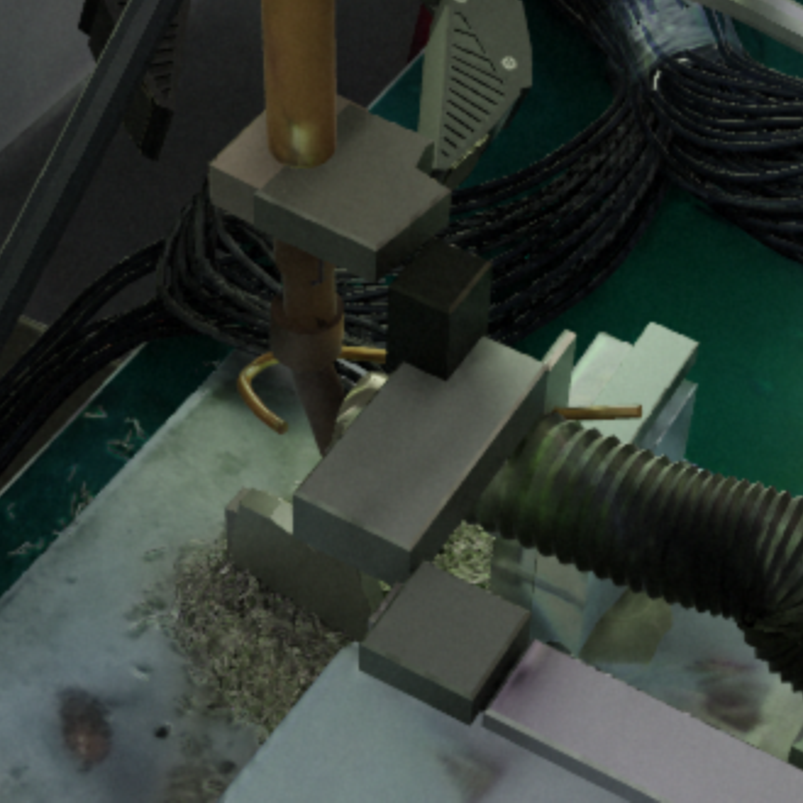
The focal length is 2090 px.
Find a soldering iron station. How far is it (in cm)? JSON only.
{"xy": [467, 391], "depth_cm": 52.5}
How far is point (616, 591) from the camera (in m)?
0.68
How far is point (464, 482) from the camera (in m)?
0.51
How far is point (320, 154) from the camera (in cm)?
52.5
